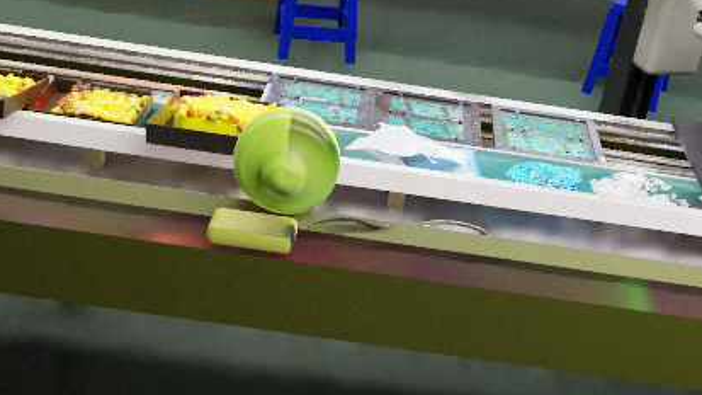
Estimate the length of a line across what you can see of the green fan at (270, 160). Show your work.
Physical size ≈ 18.6 cm
Opposite edges: (232, 160), (339, 160)
Size in pixels = 339 - 232 = 107 px
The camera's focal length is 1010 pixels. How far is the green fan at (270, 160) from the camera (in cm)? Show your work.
Distance = focal length * physical size / size in pixels = 1010 * 18.6 / 107 = 175.6 cm
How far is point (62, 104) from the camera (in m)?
2.05
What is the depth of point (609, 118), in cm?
255.1
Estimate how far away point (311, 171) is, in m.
1.75
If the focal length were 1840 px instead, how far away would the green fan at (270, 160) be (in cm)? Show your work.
Distance = focal length * physical size / size in pixels = 1840 * 18.6 / 107 = 319.9 cm
